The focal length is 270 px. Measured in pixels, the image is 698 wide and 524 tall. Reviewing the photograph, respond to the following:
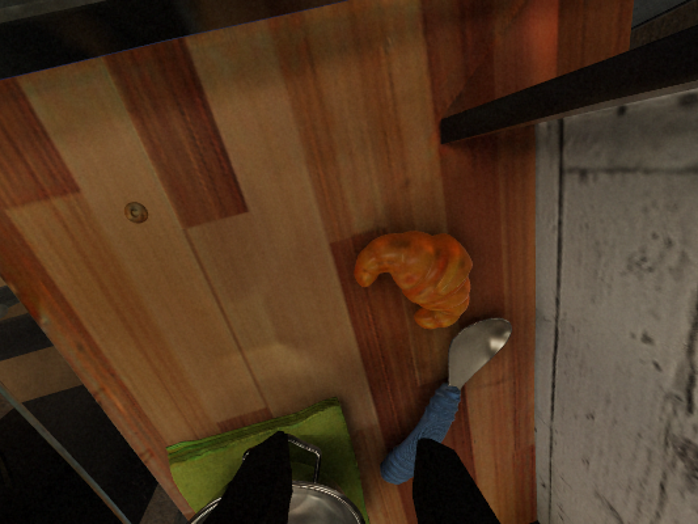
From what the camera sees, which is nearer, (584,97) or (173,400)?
(584,97)

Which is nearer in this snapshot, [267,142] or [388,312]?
[267,142]

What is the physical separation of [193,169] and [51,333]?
101 millimetres

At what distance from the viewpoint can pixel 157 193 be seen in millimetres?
111

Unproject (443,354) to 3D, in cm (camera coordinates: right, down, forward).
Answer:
(5.6, 5.5, 16.1)

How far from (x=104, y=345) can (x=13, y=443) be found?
1.696 ft

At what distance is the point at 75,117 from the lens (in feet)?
0.325

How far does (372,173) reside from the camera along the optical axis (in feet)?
0.400

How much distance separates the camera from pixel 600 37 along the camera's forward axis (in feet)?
0.390

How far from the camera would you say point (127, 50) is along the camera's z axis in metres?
0.095

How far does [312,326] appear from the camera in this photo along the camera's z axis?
142mm

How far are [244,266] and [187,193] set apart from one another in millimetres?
38

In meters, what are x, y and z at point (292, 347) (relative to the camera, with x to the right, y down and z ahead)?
(-0.030, 0.046, 0.144)

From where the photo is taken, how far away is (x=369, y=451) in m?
0.178

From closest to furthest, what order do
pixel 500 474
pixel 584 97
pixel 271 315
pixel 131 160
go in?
pixel 584 97, pixel 131 160, pixel 271 315, pixel 500 474

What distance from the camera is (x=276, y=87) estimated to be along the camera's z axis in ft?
0.347
